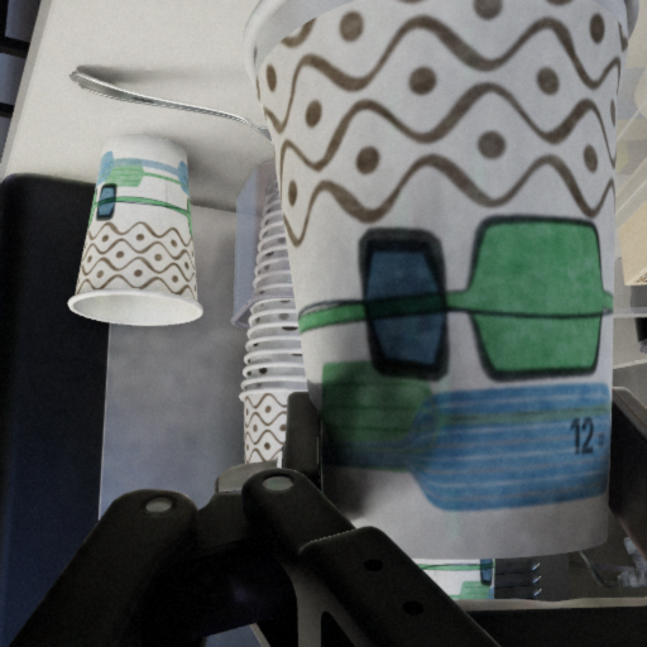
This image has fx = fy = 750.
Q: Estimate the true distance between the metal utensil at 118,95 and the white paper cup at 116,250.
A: They're about 3.8 in apart.
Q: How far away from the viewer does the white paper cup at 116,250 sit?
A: 18.8 in or so.
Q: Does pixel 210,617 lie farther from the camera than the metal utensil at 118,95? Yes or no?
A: No
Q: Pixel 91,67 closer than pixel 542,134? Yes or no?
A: No
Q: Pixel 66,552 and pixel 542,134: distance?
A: Just about 18.9 in.
